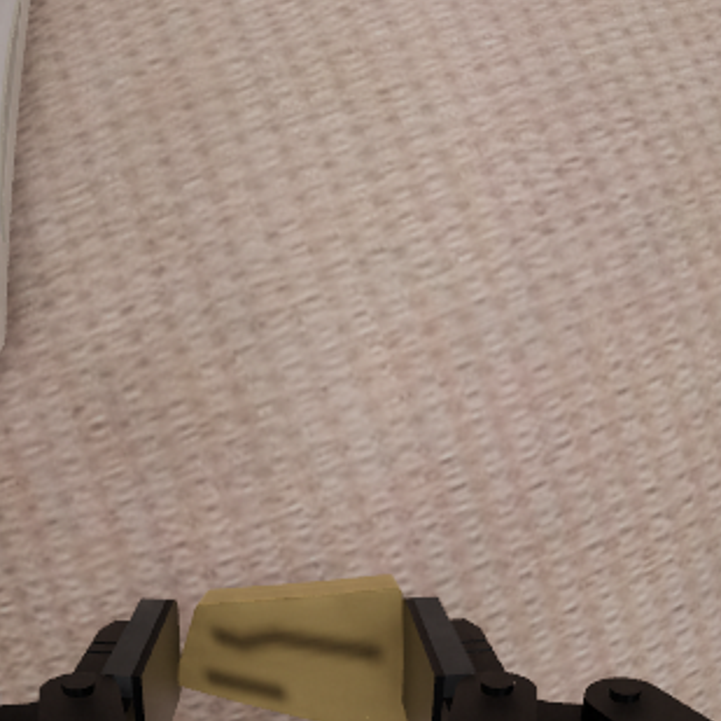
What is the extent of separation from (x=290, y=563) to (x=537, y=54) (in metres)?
0.18

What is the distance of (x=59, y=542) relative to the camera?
0.669 ft

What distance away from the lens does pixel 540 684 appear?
0.700 feet

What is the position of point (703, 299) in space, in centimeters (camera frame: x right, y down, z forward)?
(11.1, -1.9, 23.0)

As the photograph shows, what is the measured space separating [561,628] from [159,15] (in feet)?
0.75

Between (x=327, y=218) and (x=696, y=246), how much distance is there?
0.12m

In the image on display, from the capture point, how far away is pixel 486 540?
216mm

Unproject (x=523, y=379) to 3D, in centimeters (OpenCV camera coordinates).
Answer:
(4.8, 0.5, 22.1)

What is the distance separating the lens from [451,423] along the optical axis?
21.8cm

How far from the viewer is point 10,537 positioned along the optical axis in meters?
0.20

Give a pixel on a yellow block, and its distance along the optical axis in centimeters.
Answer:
(351, 624), 14.4 centimeters

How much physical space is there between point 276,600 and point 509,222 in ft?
0.44

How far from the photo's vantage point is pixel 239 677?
0.14 meters

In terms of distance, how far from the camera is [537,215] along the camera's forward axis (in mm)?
226

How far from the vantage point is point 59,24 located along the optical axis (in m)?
0.22
